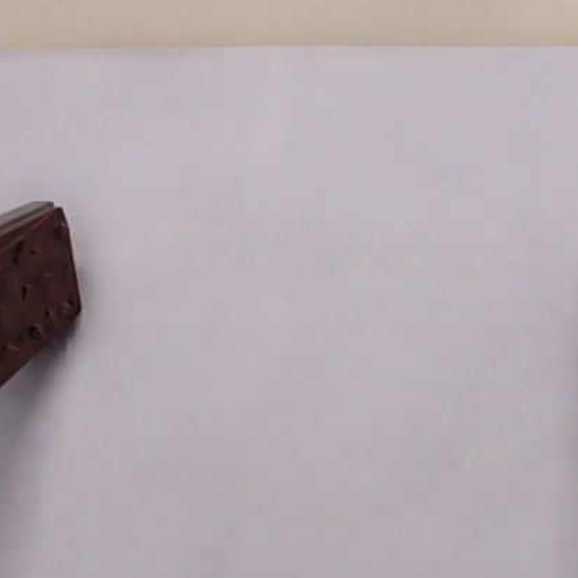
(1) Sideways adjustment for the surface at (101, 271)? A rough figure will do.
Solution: left by 5 cm
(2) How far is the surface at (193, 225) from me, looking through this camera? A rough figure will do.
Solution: roughly 11 cm
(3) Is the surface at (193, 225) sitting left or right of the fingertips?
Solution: left
